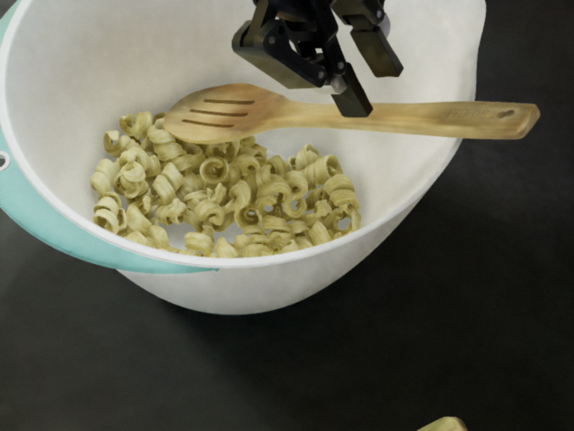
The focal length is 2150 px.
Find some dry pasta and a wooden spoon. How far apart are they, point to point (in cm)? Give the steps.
Dry pasta: at (159, 185), depth ~ 142.1 cm
Wooden spoon: at (238, 112), depth ~ 142.7 cm
Difference across the image ~ 7.1 cm
Depth difference = 142.7 - 142.1 = 0.6 cm
Distance = sqrt(difference across the image**2 + depth difference**2) = sqrt(7.1**2 + 0.6**2) = 7.1 cm
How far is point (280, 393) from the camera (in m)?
1.372
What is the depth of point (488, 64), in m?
1.531
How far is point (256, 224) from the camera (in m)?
1.427
